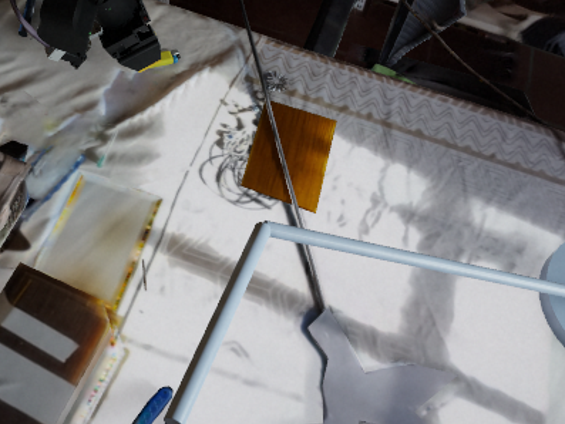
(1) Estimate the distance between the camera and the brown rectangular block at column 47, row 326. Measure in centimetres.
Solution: 74.5 cm
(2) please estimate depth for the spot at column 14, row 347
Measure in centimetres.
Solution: 72.8 cm
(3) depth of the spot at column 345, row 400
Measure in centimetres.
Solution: 77.9 cm
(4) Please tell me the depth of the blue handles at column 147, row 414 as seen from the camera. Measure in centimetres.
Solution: 72.0 cm
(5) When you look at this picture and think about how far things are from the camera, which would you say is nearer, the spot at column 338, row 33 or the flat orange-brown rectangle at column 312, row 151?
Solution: the flat orange-brown rectangle at column 312, row 151
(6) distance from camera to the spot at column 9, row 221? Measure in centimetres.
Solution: 80.1 cm
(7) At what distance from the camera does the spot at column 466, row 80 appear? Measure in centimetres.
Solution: 156.0 cm
